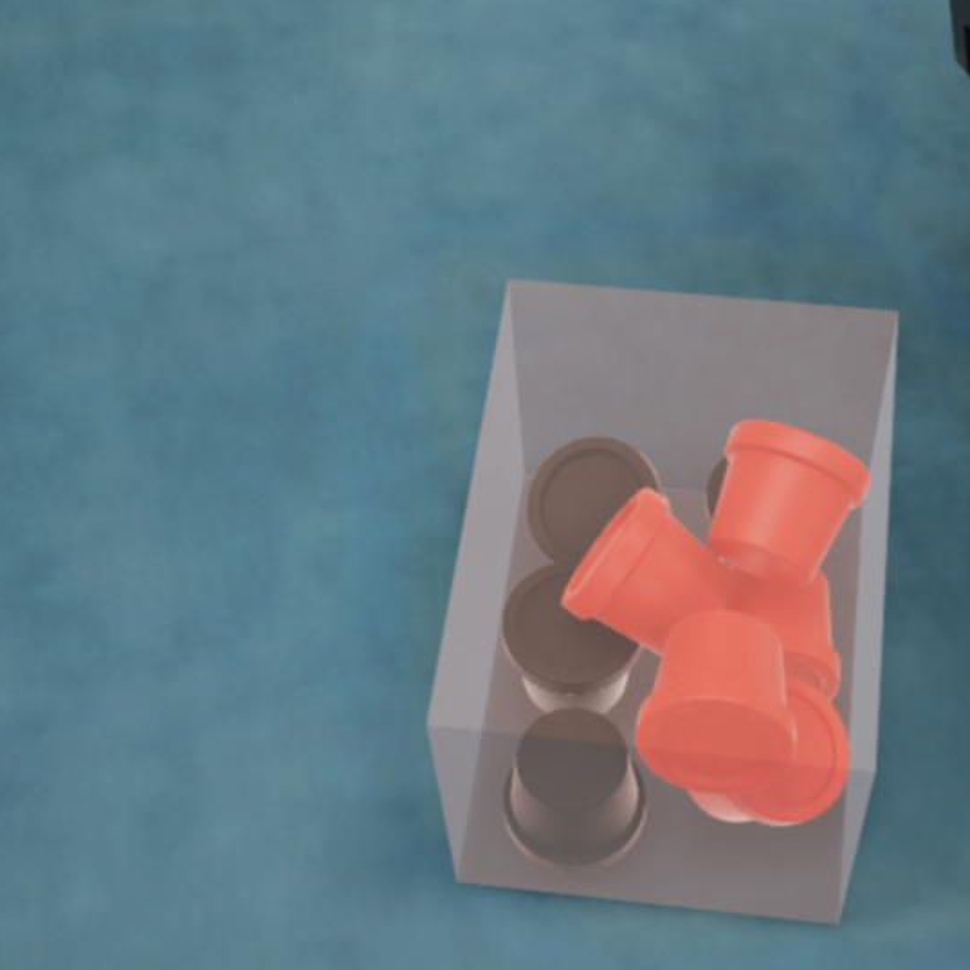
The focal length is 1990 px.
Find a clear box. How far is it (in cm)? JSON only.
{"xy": [695, 725], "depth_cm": 37.2}
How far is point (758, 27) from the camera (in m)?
0.573
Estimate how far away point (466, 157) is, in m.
0.549
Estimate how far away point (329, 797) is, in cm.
45.1
